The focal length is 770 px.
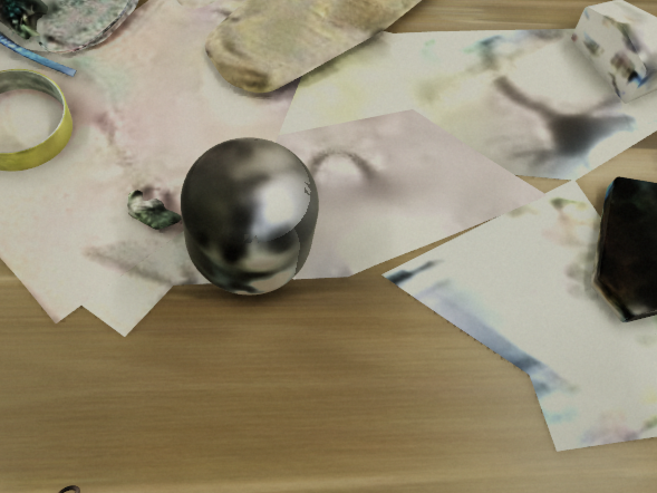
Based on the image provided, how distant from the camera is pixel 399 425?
0.56 metres

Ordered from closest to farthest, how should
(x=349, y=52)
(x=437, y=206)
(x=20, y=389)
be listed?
(x=20, y=389)
(x=437, y=206)
(x=349, y=52)

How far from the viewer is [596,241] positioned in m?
0.65

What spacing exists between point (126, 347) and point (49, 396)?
63 mm

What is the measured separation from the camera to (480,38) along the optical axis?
0.72 meters

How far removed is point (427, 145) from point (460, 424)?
241mm

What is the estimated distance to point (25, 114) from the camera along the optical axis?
0.64 m

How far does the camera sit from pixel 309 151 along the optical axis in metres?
0.65

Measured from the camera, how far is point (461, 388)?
58.2 centimetres

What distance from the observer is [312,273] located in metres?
0.60

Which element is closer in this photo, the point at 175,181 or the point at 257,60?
the point at 175,181

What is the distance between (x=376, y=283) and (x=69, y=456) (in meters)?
0.26

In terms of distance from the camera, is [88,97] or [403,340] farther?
[88,97]

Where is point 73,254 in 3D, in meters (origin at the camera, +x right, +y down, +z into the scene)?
(-0.197, 0.006, 0.589)

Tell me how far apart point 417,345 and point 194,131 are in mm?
258

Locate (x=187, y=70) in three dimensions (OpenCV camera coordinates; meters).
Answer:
(-0.123, -0.154, 0.672)

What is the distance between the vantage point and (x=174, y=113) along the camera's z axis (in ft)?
2.14
